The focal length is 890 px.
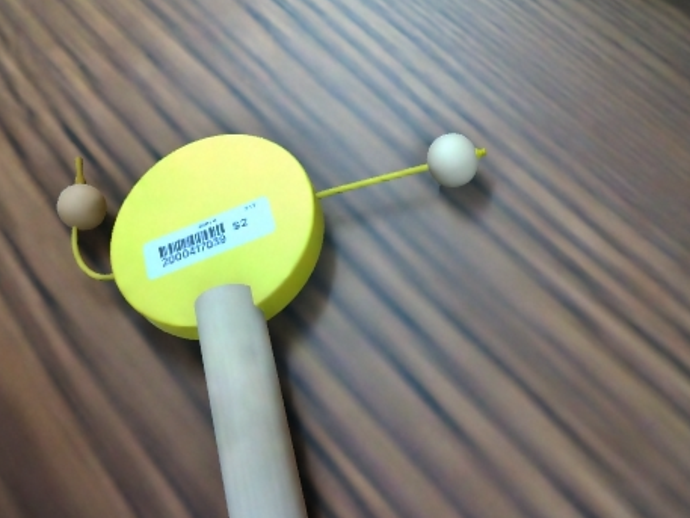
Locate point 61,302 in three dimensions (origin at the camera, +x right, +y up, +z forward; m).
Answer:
(-0.069, -0.011, 0.217)

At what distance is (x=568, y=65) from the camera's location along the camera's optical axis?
0.682 ft

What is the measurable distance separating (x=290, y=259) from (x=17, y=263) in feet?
0.258

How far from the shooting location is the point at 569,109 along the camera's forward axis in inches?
7.99

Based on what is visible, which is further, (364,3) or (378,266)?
(364,3)

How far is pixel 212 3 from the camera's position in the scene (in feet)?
0.805

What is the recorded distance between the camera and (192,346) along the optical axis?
0.665ft

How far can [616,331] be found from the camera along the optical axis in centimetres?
17.9

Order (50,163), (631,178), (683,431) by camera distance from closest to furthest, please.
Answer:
(683,431), (631,178), (50,163)

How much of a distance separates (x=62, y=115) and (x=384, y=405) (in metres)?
0.124

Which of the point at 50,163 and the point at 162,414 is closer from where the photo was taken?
the point at 162,414

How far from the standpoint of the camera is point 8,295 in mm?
222

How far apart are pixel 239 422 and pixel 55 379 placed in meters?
0.058

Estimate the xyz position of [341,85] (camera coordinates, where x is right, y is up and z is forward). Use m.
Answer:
(-0.001, 0.043, 0.222)

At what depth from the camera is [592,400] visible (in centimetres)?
17.5

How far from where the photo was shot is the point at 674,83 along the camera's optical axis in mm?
199

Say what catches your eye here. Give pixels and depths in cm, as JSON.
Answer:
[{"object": "yellow rattle drum", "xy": [178, 265], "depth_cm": 20.0}]
